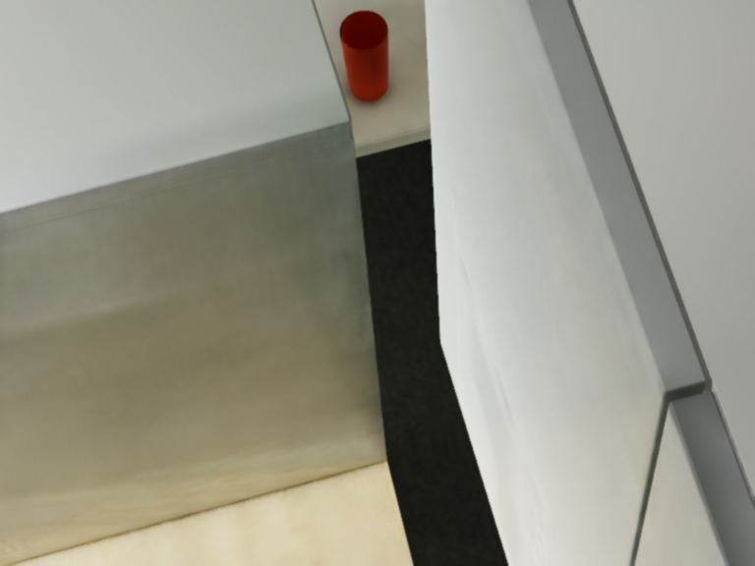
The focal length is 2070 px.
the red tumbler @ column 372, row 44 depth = 2.5 m
